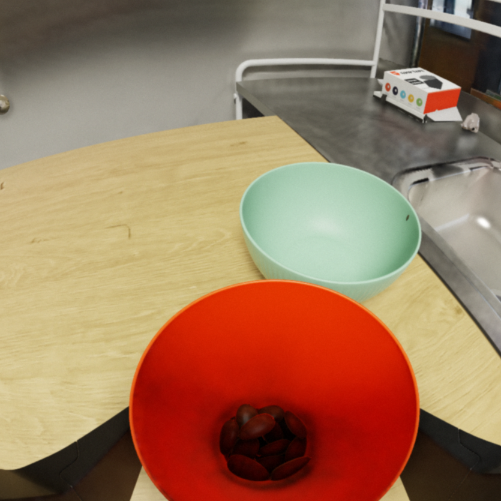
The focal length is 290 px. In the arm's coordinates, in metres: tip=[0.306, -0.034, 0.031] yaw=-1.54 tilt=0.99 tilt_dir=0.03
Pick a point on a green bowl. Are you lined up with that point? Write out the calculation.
Green bowl: pixel (315, 231)
Spot straight below the gripper: (261, 439)
Gap right in the image ≈ 0.060 m
Gap up in the image ≈ 0.194 m
Image right, in the arm's axes = (cos(yaw), sin(yaw)) = (cos(-1.54), sin(-1.54)) = (0.031, -1.000)
Image up, in the arm's axes = (-sin(yaw), cos(yaw)) = (1.000, 0.031)
Move = gap right · image right + gap up · image up = 0.060 · (0.031, -1.000) + 0.194 · (1.000, 0.031) = (0.196, -0.054) m
Goal = tip + move = (0.306, -0.034) + (0.196, -0.054) = (0.502, -0.088) m
Length of the move = √(0.196² + (-0.054)²) = 0.203 m
Lined up (within 0.02 m)? 0.203 ≥ 0.02, so no
